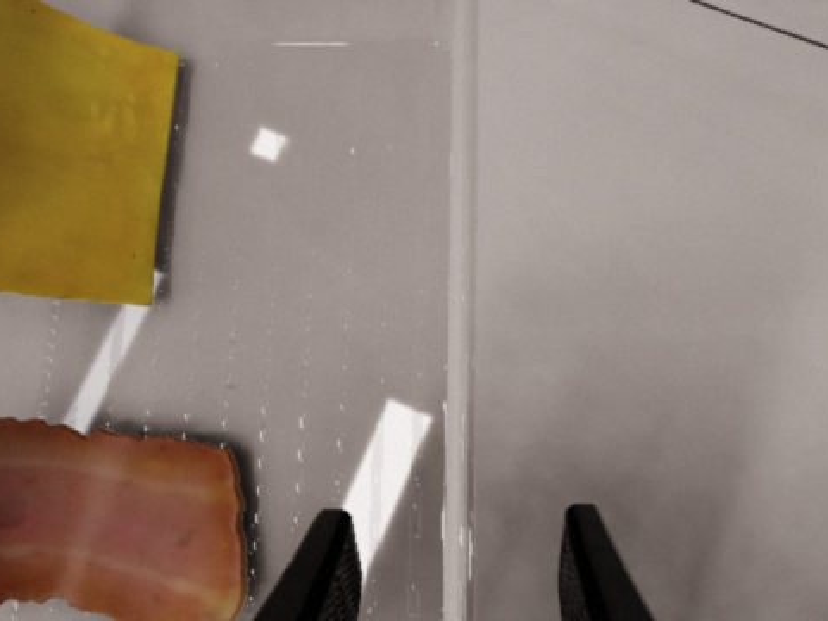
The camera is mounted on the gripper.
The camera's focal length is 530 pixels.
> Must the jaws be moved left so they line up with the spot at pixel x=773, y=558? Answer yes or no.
no
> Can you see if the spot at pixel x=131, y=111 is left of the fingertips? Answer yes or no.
yes
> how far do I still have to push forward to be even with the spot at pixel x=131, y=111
I'd say 98 millimeters.
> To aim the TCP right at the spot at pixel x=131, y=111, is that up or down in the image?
Head up to aim at the spot at pixel x=131, y=111.
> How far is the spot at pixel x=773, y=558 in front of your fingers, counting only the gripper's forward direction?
Around 23 millimeters forward.
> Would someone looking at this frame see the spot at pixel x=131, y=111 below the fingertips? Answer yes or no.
No.
